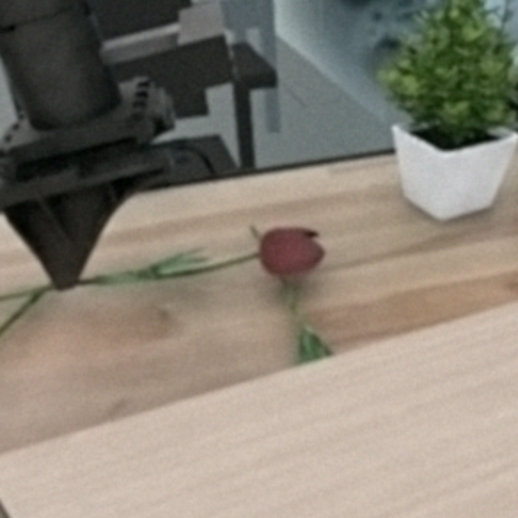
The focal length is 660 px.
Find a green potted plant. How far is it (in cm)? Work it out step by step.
Location: (446, 144)
Opposite edges: (390, 102), (515, 83)
Size in pixels = sqrt((515 - 390)^2 + (102 - 83)^2) = 126 px
Physical size ≈ 9.5 cm
Depth = focal length * physical size / size in pixels = 660 * 9.5 / 126 = 49.8 cm
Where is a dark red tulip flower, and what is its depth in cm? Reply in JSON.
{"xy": [291, 242], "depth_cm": 44.7}
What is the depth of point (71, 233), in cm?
40.2
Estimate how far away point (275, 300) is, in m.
0.46
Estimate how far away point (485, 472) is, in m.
0.14
